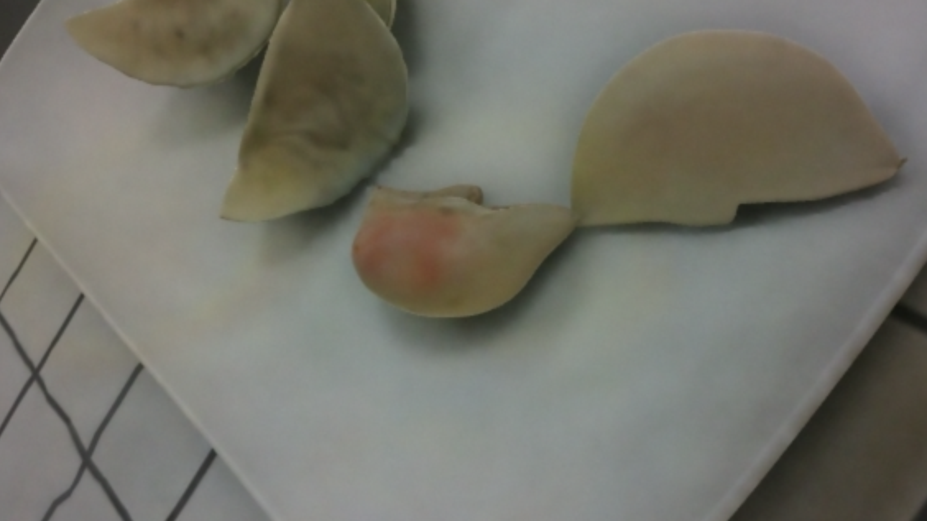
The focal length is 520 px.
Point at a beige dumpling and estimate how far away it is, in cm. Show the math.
Location: (692, 130)
Edge pixels: (740, 29), (742, 203)
Size in the image = sqrt((742 - 740)^2 + (203 - 29)^2) = 174 px
Physical size ≈ 2.6 cm
Distance from the camera = focal length * physical size / size in the image = 520 * 2.6 / 174 = 7.8 cm
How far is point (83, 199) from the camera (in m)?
0.16
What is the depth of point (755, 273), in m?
0.08
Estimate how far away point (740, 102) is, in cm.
7.5
